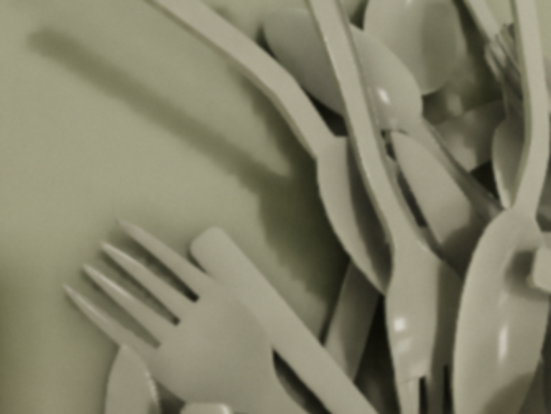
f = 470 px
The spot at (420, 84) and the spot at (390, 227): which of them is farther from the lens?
the spot at (420, 84)
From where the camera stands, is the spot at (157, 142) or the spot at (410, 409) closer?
the spot at (410, 409)
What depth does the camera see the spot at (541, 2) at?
7.0in
